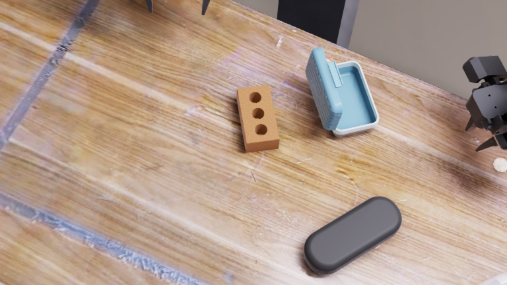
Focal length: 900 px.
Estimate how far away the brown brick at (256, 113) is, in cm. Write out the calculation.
True size ≈ 10.4 cm
Edges: (252, 86), (263, 150)
Apparent size = √((263 − 252)² + (150 − 86)²) = 65 px
Depth = focal length × true size ÷ apparent size = 900 × 10.4 ÷ 65 = 144.0 cm
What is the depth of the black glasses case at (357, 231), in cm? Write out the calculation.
True size ≈ 16.3 cm
Edges: (307, 263), (397, 206)
Apparent size = √((397 − 307)² + (263 − 206)²) = 107 px
Depth = focal length × true size ÷ apparent size = 900 × 16.3 ÷ 107 = 137.1 cm
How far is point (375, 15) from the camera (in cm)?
258.2
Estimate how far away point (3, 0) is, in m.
1.528
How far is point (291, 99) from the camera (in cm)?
146.2
